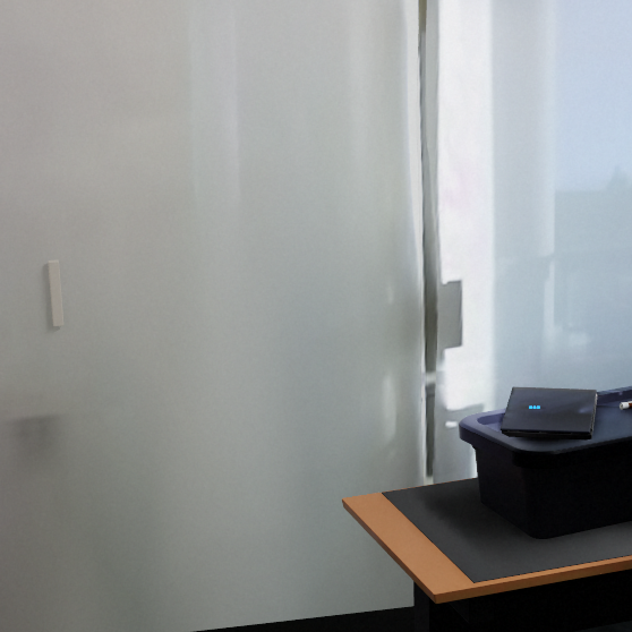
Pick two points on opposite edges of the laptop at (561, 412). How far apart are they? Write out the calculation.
Actual size ≈ 21.4 cm
Opposite edges: (505, 411), (594, 414)
Apparent size = √((594 - 505)² + (414 - 411)²) = 89 px
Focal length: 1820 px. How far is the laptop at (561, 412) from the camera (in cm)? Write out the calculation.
Distance = focal length × actual size / apparent size = 1820 × 21.4 / 89 = 437.6 cm
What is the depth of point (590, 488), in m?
4.226
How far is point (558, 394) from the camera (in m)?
4.496
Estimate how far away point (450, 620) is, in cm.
430.1
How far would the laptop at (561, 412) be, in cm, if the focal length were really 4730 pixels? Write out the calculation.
Distance = focal length × actual size / apparent size = 4730 × 21.4 / 89 = 1137.3 cm
